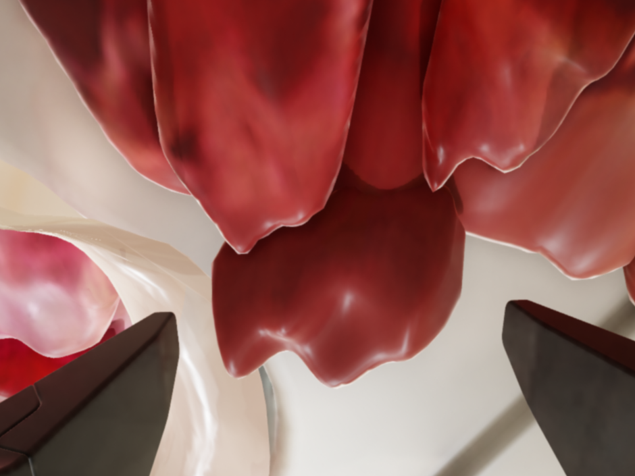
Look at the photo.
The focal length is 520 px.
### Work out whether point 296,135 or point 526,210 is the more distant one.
Point 526,210.

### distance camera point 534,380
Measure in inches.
~3.9 inches.

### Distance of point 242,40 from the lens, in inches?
~3.8 inches.

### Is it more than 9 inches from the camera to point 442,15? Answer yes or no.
No.

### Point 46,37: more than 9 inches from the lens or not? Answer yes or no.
No.

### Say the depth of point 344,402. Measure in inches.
~7.8 inches.

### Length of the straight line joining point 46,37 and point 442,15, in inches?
~3.4 inches.

